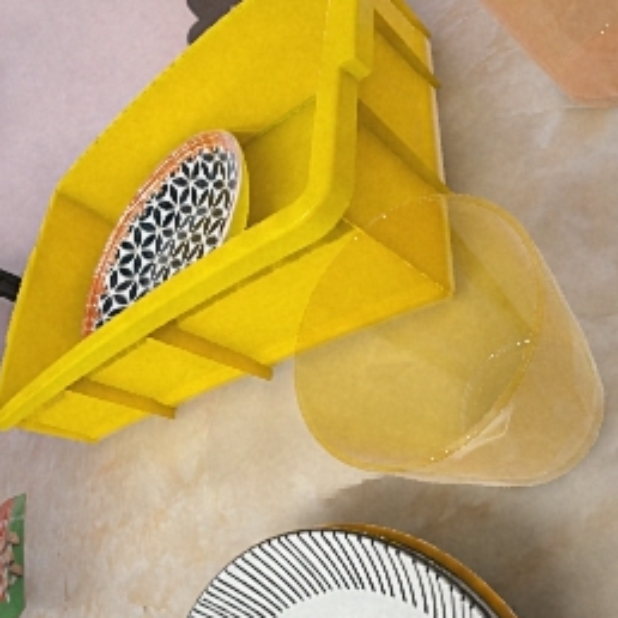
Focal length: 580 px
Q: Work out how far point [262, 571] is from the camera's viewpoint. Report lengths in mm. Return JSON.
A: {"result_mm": 228}
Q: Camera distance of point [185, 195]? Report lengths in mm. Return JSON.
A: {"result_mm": 482}
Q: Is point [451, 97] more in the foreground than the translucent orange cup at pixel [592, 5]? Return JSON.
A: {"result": false}
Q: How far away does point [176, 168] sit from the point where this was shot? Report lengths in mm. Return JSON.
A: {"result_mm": 480}
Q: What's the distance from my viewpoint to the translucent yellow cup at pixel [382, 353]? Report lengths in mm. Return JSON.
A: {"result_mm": 210}
